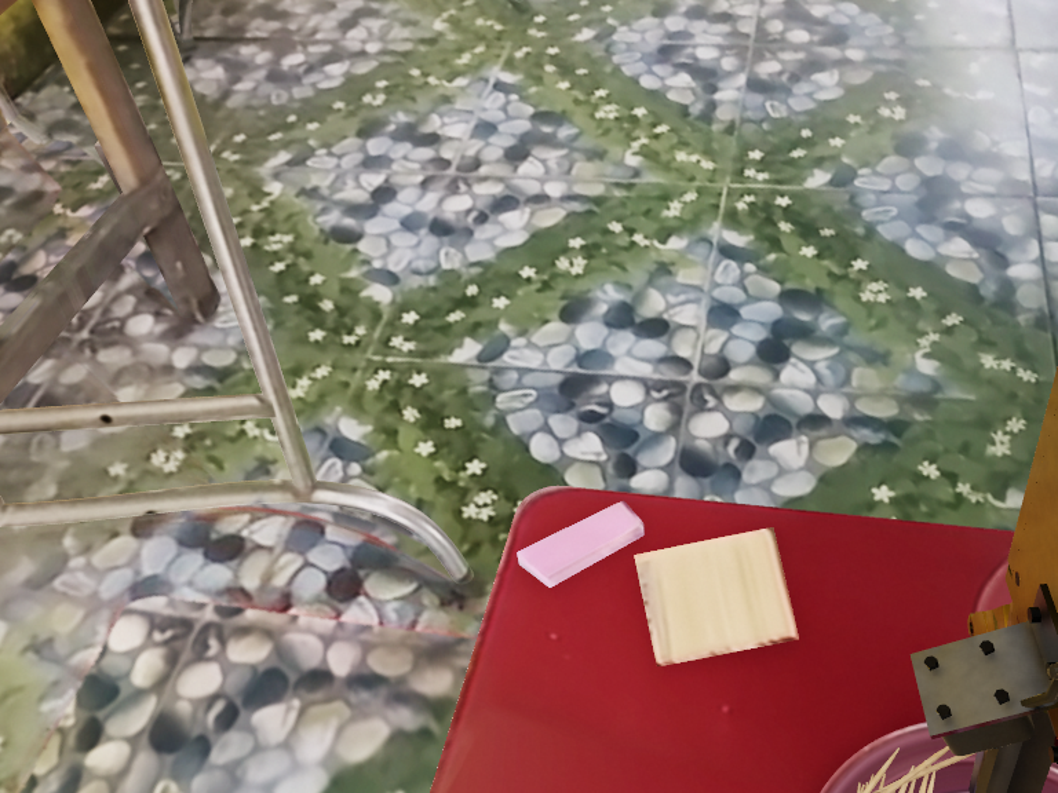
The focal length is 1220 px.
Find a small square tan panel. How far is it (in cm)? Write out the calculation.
Location: (688, 616)
Opposite edges: (646, 611), (786, 583)
Span in the image = sqrt((786 - 646)^2 + (611 - 583)^2) = 143 px
Real span ≈ 6.5 cm
Depth = focal length * real span / span in the image = 1220 * 6.5 / 143 = 55.5 cm
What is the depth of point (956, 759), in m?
0.489
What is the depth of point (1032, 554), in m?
0.345
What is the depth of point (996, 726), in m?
0.337
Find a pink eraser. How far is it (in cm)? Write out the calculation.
Location: (555, 555)
Opposite edges: (529, 571), (637, 517)
Span in the image = sqrt((637 - 529)^2 + (571 - 517)^2) = 121 px
Real span ≈ 5.9 cm
Depth = focal length * real span / span in the image = 1220 * 5.9 / 121 = 59.5 cm
